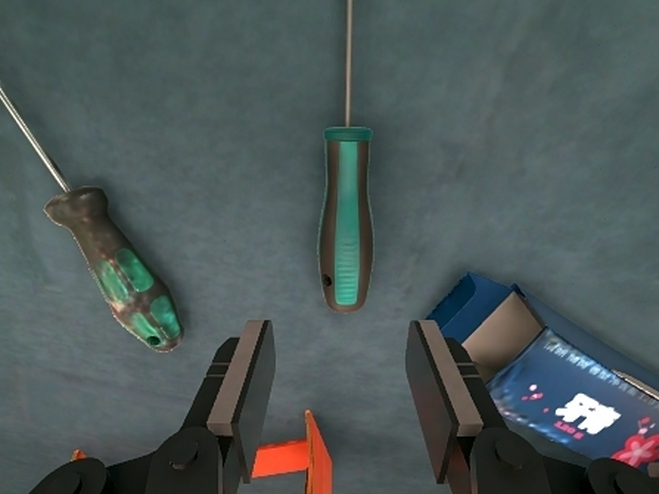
**Depth-wise, the teal handled screwdriver located at x=341, y=207 or the green handled screwdriver located at x=137, y=282: which comes first?**
teal handled screwdriver

**What's the z-distance of the point at x=360, y=159 from the camera? Measure in cm.**
12.5

**Compared with the point at x=249, y=406, is the point at x=347, y=193 closer to the camera?**
no

**What distance is the point at x=356, y=230 from the camera at? Measure in cm.**
13.2

